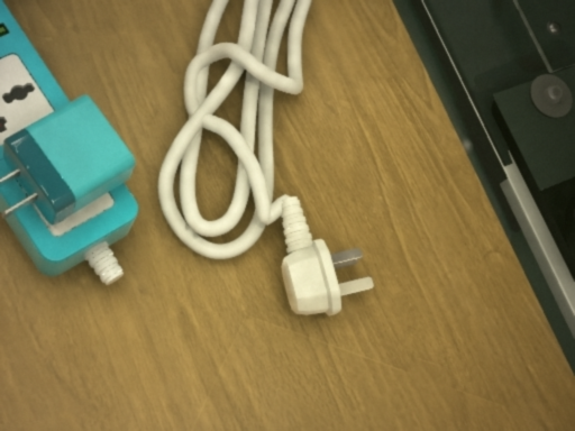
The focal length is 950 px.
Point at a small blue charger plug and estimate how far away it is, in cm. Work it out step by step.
Pixel: (56, 165)
Endpoints: (29, 124), (81, 208)
Apparent size = √((81 − 29)² + (208 − 124)²) = 99 px
Physical size ≈ 4.2 cm
Depth = focal length × physical size ÷ apparent size = 950 × 4.2 ÷ 99 = 40.3 cm
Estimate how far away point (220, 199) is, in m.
0.477
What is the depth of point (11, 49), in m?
0.437
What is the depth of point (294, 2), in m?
0.525
